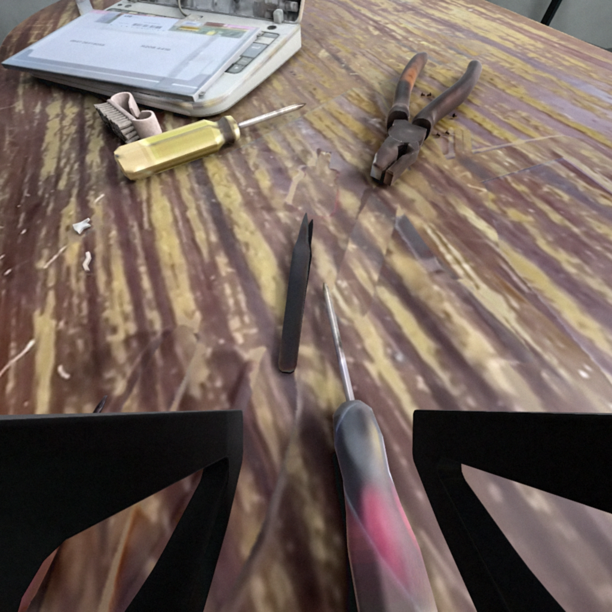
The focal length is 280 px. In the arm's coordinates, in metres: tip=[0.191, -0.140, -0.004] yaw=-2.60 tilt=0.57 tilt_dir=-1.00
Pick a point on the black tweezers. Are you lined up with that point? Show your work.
Black tweezers: at (294, 294)
Going straight down, the gripper lands at: (321, 447)
Error right in the picture ≈ -0.013 m
Error up in the picture ≈ 0.075 m
Picture right, in the arm's axes = (cos(yaw), sin(yaw)) = (cos(-2.60), sin(-2.60)) = (-0.857, -0.516)
Picture up, in the arm's axes = (-sin(yaw), cos(yaw)) = (0.516, -0.857)
Move = error right × picture right + error up × picture up = -0.013 × (-0.857, -0.516) + 0.075 × (0.516, -0.857) = (0.050, -0.058) m
Target = tip + move = (0.191, -0.140) + (0.050, -0.058) = (0.241, -0.198) m
Length of the move = √(0.050² + (-0.058)²) = 0.077 m
Lined up (within 0.02 m)? 0.077 ≥ 0.02, so no
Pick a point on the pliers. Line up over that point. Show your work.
Pliers: at (408, 140)
Going straight down, the gripper lands at: (321, 447)
Error right in the picture ≈ 0.072 m
Error up in the picture ≈ 0.211 m
Picture right, in the arm's axes = (cos(yaw), sin(yaw)) = (cos(-2.60), sin(-2.60)) = (-0.857, -0.516)
Picture up, in the arm's axes = (-sin(yaw), cos(yaw)) = (0.516, -0.857)
Move = error right × picture right + error up × picture up = 0.072 × (-0.857, -0.516) + 0.211 × (0.516, -0.857) = (0.047, -0.218) m
Target = tip + move = (0.191, -0.140) + (0.047, -0.218) = (0.238, -0.358) m
Length of the move = √(0.047² + (-0.218)²) = 0.223 m
Already lined up (within 0.02 m)? 0.223 ≥ 0.02, so no
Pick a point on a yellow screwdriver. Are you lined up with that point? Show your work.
Yellow screwdriver: at (149, 154)
Going straight down, the gripper lands at: (321, 447)
Error right in the picture ≈ -0.122 m
Error up in the picture ≈ 0.191 m
Picture right, in the arm's axes = (cos(yaw), sin(yaw)) = (cos(-2.60), sin(-2.60)) = (-0.857, -0.516)
Picture up, in the arm's axes = (-sin(yaw), cos(yaw)) = (0.516, -0.857)
Move = error right × picture right + error up × picture up = -0.122 × (-0.857, -0.516) + 0.191 × (0.516, -0.857) = (0.203, -0.101) m
Target = tip + move = (0.191, -0.140) + (0.203, -0.101) = (0.394, -0.241) m
Length of the move = √(0.203² + (-0.101)²) = 0.227 m
Lined up (within 0.02 m)? 0.227 ≥ 0.02, so no
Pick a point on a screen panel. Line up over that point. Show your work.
Screen panel: at (168, 57)
Going straight down, the gripper lands at: (321, 447)
Error right in the picture ≈ -0.145 m
Error up in the picture ≈ 0.350 m
Picture right, in the arm's axes = (cos(yaw), sin(yaw)) = (cos(-2.60), sin(-2.60)) = (-0.857, -0.516)
Picture up, in the arm's axes = (-sin(yaw), cos(yaw)) = (0.516, -0.857)
Move = error right × picture right + error up × picture up = -0.145 × (-0.857, -0.516) + 0.350 × (0.516, -0.857) = (0.305, -0.225) m
Target = tip + move = (0.191, -0.140) + (0.305, -0.225) = (0.496, -0.365) m
Length of the move = √(0.305² + (-0.225)²) = 0.379 m
Already lined up (within 0.02 m)? 0.379 ≥ 0.02, so no
